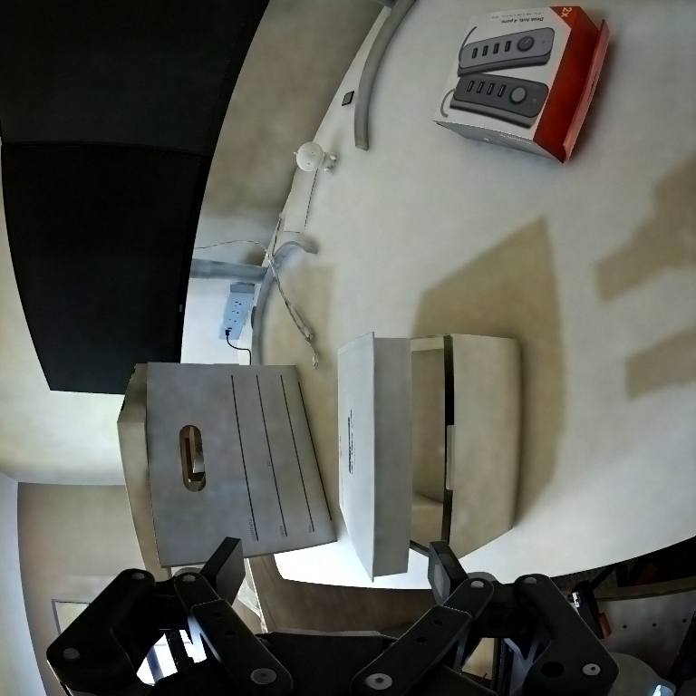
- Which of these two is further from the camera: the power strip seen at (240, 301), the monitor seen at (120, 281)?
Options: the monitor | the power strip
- the power strip
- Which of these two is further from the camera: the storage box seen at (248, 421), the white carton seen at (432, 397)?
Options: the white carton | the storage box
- the storage box
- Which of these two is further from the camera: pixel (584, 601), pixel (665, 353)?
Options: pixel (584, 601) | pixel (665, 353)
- pixel (584, 601)
